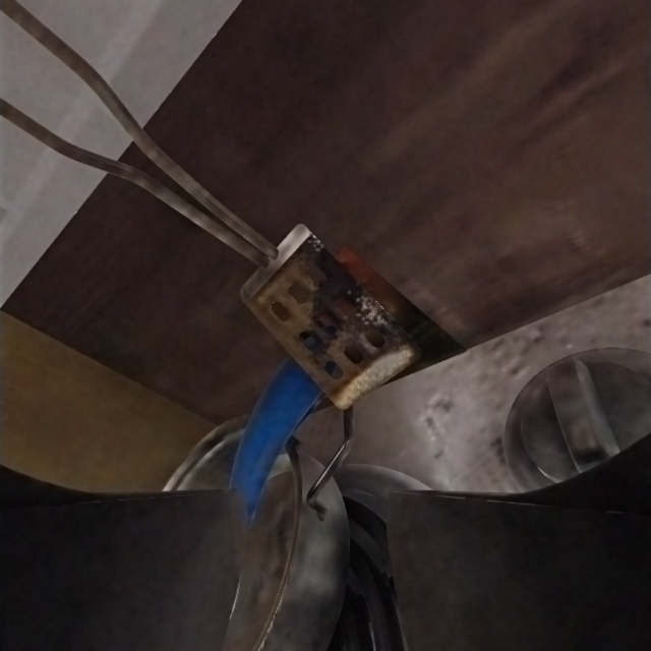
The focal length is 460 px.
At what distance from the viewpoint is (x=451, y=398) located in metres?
0.17

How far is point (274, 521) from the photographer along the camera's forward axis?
17.6cm

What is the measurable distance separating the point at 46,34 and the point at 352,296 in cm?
6.9

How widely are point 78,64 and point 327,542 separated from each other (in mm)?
128

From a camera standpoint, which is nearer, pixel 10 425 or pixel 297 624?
pixel 297 624

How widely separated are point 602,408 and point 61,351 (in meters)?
0.21

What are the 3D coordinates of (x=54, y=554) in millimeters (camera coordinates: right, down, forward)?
(-20, 17, 33)

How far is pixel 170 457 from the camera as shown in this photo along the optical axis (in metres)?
0.23

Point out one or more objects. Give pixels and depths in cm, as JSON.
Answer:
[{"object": "slotted spatula", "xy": [371, 314], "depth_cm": 10.3}]

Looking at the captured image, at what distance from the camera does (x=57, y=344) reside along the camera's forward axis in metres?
0.21

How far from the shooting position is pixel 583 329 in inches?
5.96

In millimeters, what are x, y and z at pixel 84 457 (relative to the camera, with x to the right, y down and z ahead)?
(-104, 57, 197)

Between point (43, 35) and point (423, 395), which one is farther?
point (423, 395)

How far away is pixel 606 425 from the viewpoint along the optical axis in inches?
4.55

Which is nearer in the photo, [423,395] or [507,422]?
[507,422]

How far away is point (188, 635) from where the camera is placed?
6.3cm

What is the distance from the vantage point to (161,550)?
0.173ft

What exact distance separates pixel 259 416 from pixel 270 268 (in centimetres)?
5.7
